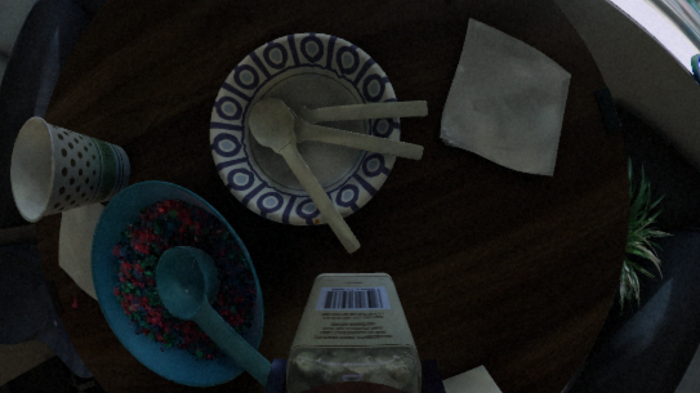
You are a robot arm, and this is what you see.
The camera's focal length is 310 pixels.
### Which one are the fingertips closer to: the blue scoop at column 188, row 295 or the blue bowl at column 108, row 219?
blue scoop

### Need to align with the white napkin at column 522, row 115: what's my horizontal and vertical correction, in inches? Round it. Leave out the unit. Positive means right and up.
[+6, +4]

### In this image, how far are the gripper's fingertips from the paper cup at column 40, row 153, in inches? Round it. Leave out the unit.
13

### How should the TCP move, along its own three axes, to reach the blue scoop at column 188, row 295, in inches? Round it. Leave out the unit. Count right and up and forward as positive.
[-6, -2, +5]

